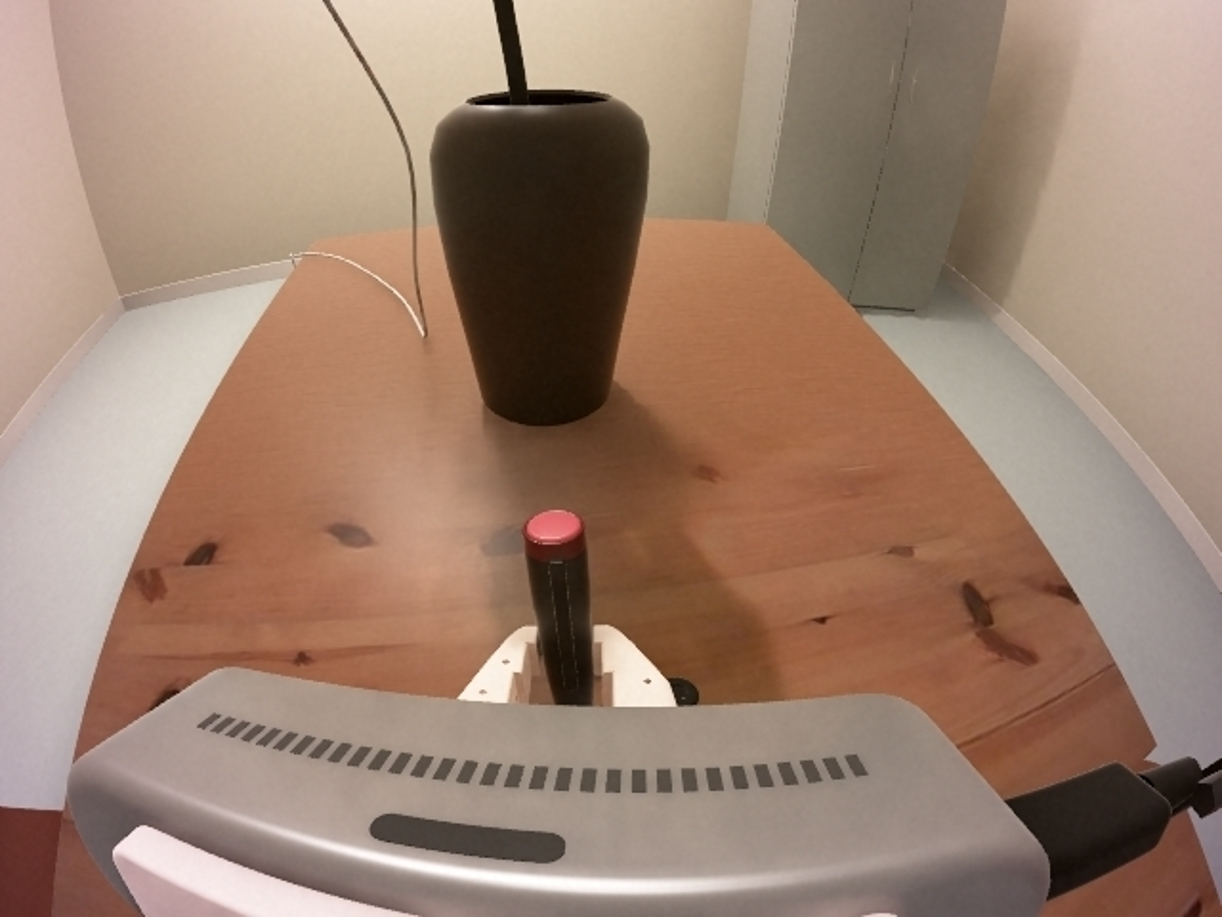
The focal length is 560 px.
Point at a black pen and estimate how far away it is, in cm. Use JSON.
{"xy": [560, 556], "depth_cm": 11.1}
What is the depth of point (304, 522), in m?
0.383
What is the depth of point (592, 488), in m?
0.423
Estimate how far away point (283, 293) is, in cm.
66.4
